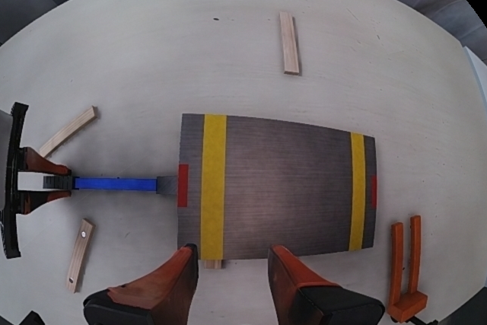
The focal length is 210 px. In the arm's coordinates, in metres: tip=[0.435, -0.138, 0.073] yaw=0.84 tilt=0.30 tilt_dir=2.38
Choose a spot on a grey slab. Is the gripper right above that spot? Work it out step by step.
Grey slab: pixel (245, 186)
Spot straight below the gripper: (234, 239)
Gap right in the image ≈ 0.007 m
Gap up in the image ≈ 0.044 m
Image right, in the arm's axes = (cos(yaw), sin(yaw)) = (cos(0.84), sin(0.84)) = (0.667, 0.745)
Image up, in the arm's axes = (-sin(yaw), cos(yaw)) = (-0.745, 0.667)
Move = gap right × image right + gap up × image up = 0.007 × (0.667, 0.745) + 0.044 × (-0.745, 0.667) = (-0.028, 0.035) m
Goal = tip + move = (0.435, -0.138) + (-0.028, 0.035) = (0.407, -0.103) m
Length of the move = √((-0.028)² + 0.035²) = 0.045 m
Lined up (within 0.02 m)? 0.045 ≥ 0.02, so no
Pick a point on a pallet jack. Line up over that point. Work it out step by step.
Pallet jack: pixel (399, 303)
Spot straight below the gripper: (234, 239)
Gap right in the image ≈ 0.231 m
Gap up in the image ≈ -0.106 m
Image right, in the arm's axes = (cos(yaw), sin(yaw)) = (cos(0.84), sin(0.84)) = (0.667, 0.745)
Image up, in the arm's axes = (-sin(yaw), cos(yaw)) = (-0.745, 0.667)
Move = gap right × image right + gap up × image up = 0.231 × (0.667, 0.745) + (-0.106) × (-0.745, 0.667) = (0.233, 0.101) m
Goal = tip + move = (0.435, -0.138) + (0.233, 0.101) = (0.668, -0.037) m
Length of the move = √(0.233² + 0.101²) = 0.254 m
Lined up already (within 0.02 m)? 0.254 ≥ 0.02, so no
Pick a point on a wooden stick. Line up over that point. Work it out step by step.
Wooden stick: pixel (78, 264)
Spot straight below the gripper: (234, 239)
Gap right in the image ≈ -0.190 m
Gap up in the image ≈ -0.058 m
Image right, in the arm's axes = (cos(yaw), sin(yaw)) = (cos(0.84), sin(0.84)) = (0.667, 0.745)
Image up, in the arm's axes = (-sin(yaw), cos(yaw)) = (-0.745, 0.667)
Move = gap right × image right + gap up × image up = -0.190 × (0.667, 0.745) + (-0.058) × (-0.745, 0.667) = (-0.084, -0.180) m
Goal = tip + move = (0.435, -0.138) + (-0.084, -0.180) = (0.351, -0.318) m
Length of the move = √((-0.084)² + (-0.180)²) = 0.199 m
Lined up already (within 0.02 m)? 0.199 ≥ 0.02, so no
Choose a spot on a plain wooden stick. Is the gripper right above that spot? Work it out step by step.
Plain wooden stick: pixel (285, 22)
Spot straight below the gripper: (234, 239)
Gap right in the image ≈ 0.060 m
Gap up in the image ≈ 0.262 m
Image right, in the arm's axes = (cos(yaw), sin(yaw)) = (cos(0.84), sin(0.84)) = (0.667, 0.745)
Image up, in the arm's axes = (-sin(yaw), cos(yaw)) = (-0.745, 0.667)
Move = gap right × image right + gap up × image up = 0.060 × (0.667, 0.745) + 0.262 × (-0.745, 0.667) = (-0.155, 0.219) m
Goal = tip + move = (0.435, -0.138) + (-0.155, 0.219) = (0.280, 0.081) m
Length of the move = √((-0.155)² + 0.219²) = 0.268 m
Lined up (within 0.02 m)? 0.268 ≥ 0.02, so no
